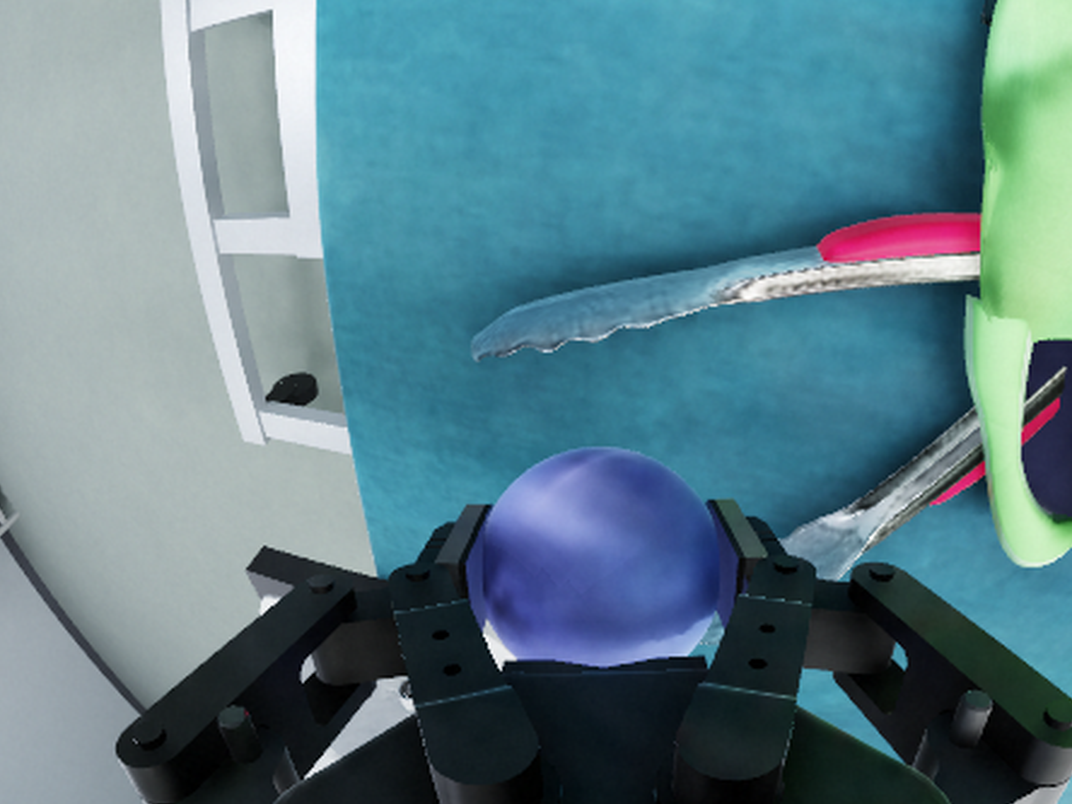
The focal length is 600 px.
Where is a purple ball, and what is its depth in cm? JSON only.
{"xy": [563, 590], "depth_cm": 11.9}
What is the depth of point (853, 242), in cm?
13.4
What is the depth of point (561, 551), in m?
0.12
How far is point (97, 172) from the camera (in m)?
0.97
